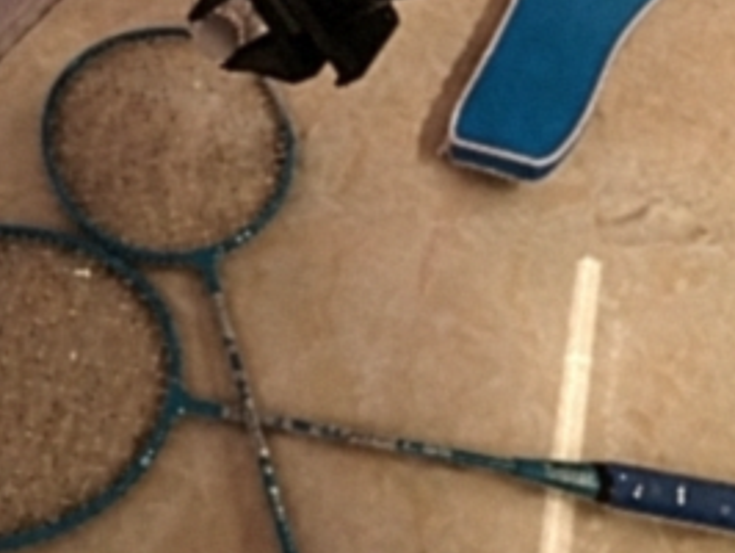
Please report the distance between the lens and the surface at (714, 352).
~0.450 meters
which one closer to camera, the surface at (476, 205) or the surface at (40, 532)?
the surface at (40, 532)
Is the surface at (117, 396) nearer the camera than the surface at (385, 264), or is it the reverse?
the surface at (117, 396)
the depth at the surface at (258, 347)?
~0.362 meters
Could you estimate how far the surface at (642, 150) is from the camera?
~0.519 meters
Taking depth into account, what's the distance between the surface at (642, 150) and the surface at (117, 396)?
~0.473 meters
